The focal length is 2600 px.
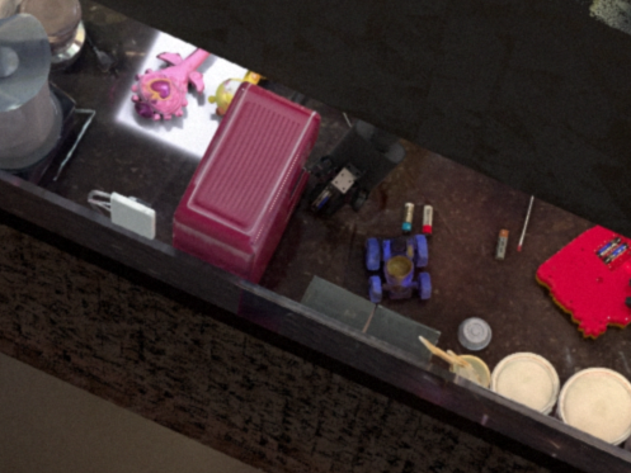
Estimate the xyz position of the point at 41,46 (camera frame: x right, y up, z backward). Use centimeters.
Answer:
(-41.6, 28.9, -395.7)

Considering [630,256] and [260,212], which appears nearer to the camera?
[260,212]

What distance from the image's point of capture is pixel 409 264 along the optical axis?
13.972 ft

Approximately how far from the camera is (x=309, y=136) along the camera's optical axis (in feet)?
13.240

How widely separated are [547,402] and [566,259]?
0.280m

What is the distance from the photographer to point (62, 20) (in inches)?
167.42

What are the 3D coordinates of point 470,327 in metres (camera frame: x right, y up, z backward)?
(0.254, -0.150, -4.257)

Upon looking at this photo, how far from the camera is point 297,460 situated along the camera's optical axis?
4953 mm

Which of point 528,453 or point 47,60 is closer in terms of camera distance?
point 47,60

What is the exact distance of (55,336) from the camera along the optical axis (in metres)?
4.815

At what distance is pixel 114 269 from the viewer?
430.2 centimetres

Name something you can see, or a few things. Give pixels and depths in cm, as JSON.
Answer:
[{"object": "pink heart wand toy", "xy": [166, 98], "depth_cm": 433.4}, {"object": "blue toy car", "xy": [401, 256], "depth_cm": 425.4}, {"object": "red coffee machine", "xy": [272, 151], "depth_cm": 402.2}, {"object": "blender jug lid", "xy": [20, 64], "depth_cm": 394.6}, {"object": "red toy", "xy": [597, 303], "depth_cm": 426.9}]

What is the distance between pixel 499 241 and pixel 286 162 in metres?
0.474

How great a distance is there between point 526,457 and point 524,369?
17.2 centimetres

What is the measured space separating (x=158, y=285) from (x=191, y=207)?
34.2 centimetres

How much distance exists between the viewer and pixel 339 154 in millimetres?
4175

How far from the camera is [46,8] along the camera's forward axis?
4256 mm

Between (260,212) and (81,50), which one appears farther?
(81,50)
